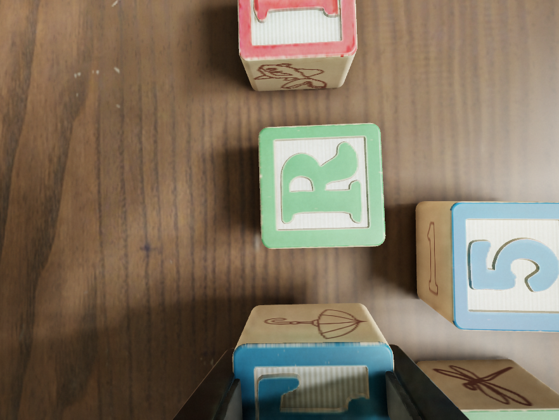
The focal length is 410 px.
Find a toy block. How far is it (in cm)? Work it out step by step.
Position in the image: (461, 251)
Opposite edges: (501, 201), (501, 331)
Size in the image = 331 - 201 = 130 px
Physical size ≈ 3.0 cm
Depth = focal length × physical size / size in the image = 410 × 3.0 / 130 = 9.5 cm
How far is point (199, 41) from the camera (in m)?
0.136
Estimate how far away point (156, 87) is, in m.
0.136
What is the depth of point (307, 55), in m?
0.103
